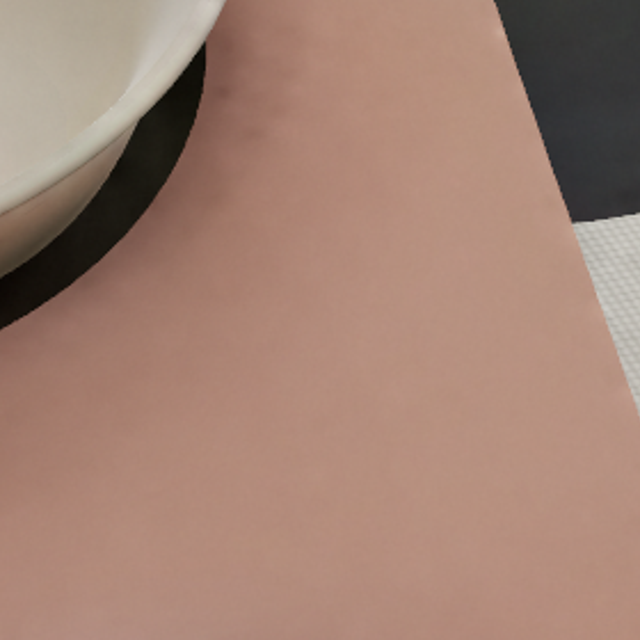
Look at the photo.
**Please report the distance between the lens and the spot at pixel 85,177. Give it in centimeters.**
27.2

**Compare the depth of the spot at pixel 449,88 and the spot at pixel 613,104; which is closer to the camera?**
spot at pixel 449,88

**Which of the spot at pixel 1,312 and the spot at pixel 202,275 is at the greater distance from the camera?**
spot at pixel 1,312

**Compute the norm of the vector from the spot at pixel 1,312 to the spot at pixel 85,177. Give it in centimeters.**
6.7

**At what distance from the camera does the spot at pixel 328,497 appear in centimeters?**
25.1

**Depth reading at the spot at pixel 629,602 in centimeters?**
23.7

